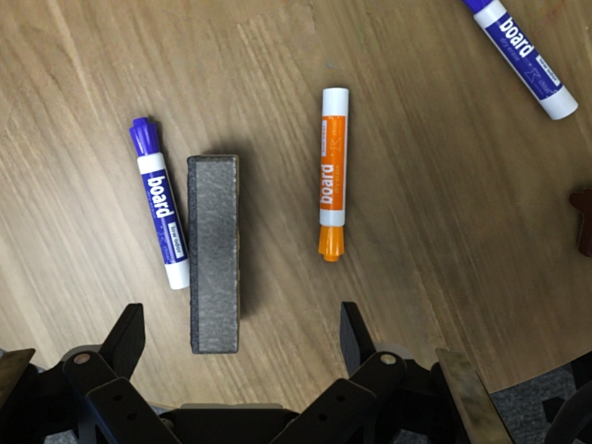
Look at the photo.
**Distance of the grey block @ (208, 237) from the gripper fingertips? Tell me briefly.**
6.8cm from the fingertips.

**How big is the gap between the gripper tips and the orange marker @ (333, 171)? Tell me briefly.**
roughly 12.7cm

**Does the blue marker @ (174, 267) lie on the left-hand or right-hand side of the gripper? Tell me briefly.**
Easy: left.

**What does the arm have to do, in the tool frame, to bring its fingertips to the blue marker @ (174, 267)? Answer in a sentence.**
You'd move 5.2cm to the left, 2.0cm down and 9.1cm forward.

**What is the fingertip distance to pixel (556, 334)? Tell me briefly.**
Looks like 27.3cm.

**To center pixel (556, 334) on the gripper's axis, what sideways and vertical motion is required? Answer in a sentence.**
The in-plane displacement from the gripper axis to pixel (556, 334) amounts to 23.5cm to the right and 8.5cm down.

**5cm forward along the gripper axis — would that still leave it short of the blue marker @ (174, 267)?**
yep

